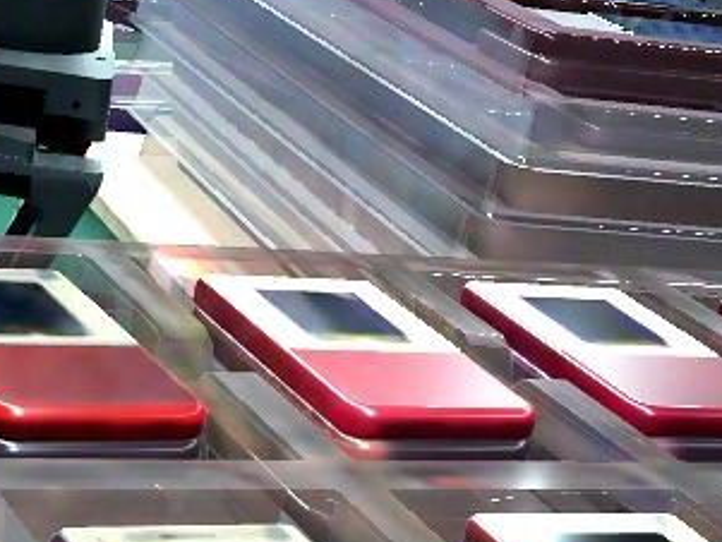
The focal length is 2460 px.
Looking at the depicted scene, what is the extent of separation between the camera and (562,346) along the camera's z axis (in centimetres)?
64.6

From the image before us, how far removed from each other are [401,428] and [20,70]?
0.711ft

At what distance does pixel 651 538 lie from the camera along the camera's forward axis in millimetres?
522

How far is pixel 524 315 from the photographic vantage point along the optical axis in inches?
26.35

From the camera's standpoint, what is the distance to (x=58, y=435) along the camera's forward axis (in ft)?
1.765

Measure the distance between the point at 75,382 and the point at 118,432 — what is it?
0.019 metres

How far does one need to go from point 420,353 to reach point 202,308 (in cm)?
6.4

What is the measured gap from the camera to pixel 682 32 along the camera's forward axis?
871mm

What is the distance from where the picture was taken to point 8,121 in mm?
823

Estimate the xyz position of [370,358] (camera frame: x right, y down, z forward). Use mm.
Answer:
(2, 22, 610)

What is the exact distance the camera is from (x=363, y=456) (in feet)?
1.885

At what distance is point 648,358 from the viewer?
0.651m

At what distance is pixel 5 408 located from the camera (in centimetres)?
53.3

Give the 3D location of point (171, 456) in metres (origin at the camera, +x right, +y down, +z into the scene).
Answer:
(-0.042, 0.042, 0.553)

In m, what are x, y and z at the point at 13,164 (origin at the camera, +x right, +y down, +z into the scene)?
(-0.104, -0.032, 0.741)

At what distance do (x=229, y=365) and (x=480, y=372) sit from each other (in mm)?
66

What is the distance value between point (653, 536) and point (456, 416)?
0.243 ft
